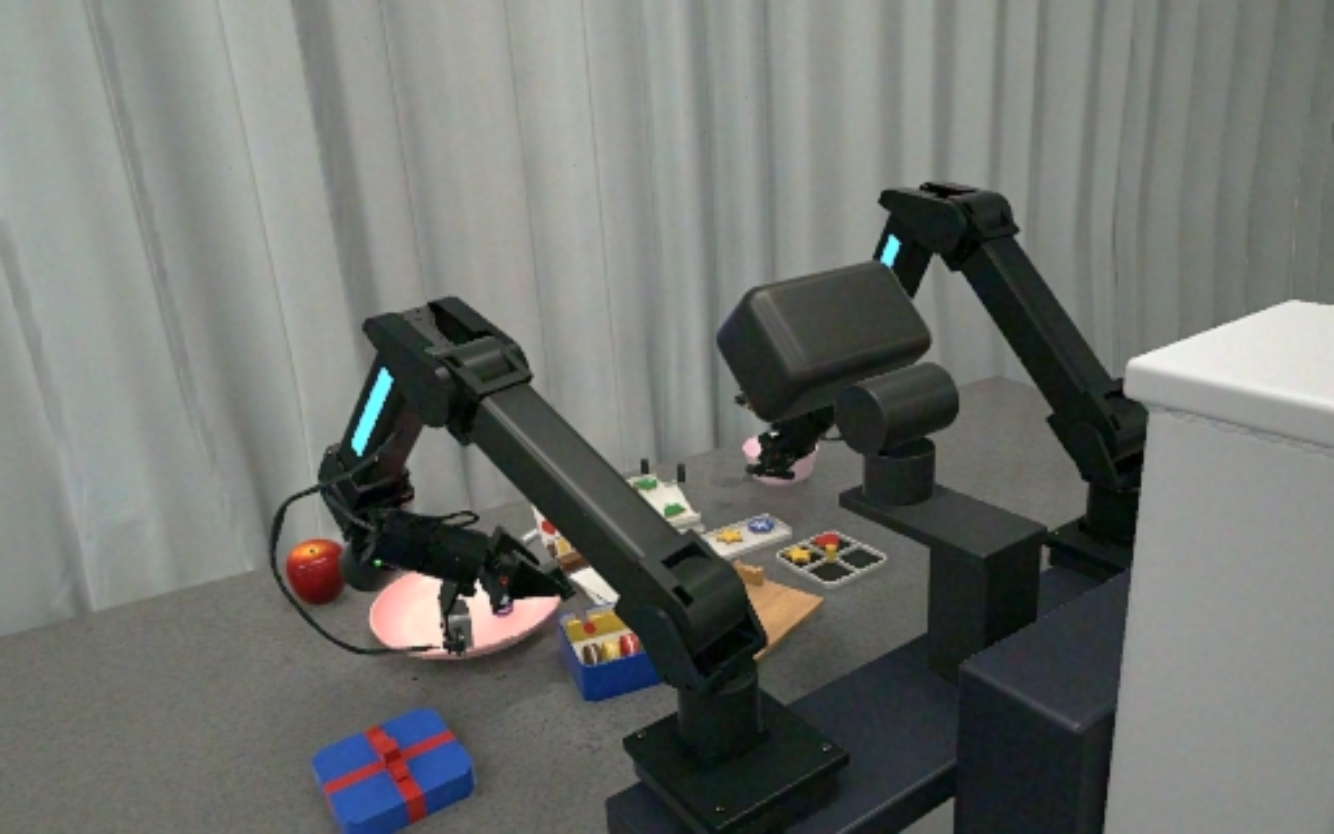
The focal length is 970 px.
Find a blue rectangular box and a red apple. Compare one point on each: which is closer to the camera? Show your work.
Blue rectangular box: pixel (376, 785), depth ≈ 90.3 cm
Red apple: pixel (321, 559), depth ≈ 124.7 cm
Depths: 90.3 < 124.7
Closer to the camera: blue rectangular box
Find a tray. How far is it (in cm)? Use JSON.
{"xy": [822, 572], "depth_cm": 126.8}
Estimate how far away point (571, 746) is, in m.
0.98
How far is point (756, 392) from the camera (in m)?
0.86
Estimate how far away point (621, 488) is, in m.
0.73
